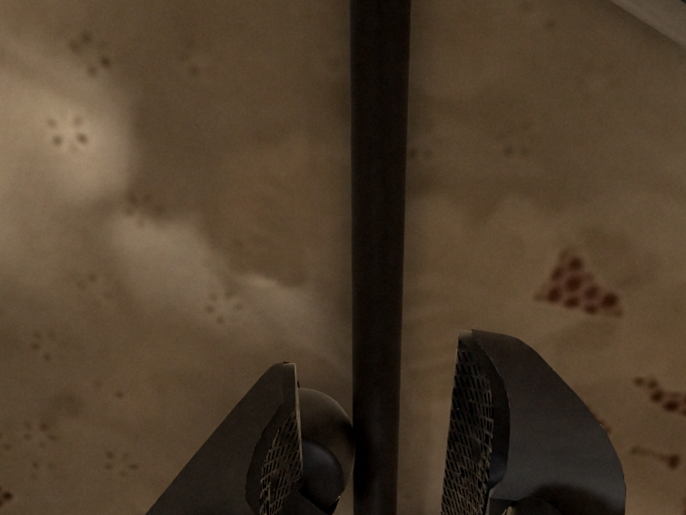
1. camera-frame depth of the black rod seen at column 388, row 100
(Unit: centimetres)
About 12.6 centimetres
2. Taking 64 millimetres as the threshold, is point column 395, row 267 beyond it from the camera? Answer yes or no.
Yes
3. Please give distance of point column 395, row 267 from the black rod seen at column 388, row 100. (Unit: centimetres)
About 4.1 centimetres
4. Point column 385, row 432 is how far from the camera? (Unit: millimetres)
About 158 millimetres
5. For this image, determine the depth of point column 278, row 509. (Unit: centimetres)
About 11.2 centimetres
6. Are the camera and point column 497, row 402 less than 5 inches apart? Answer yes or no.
Yes
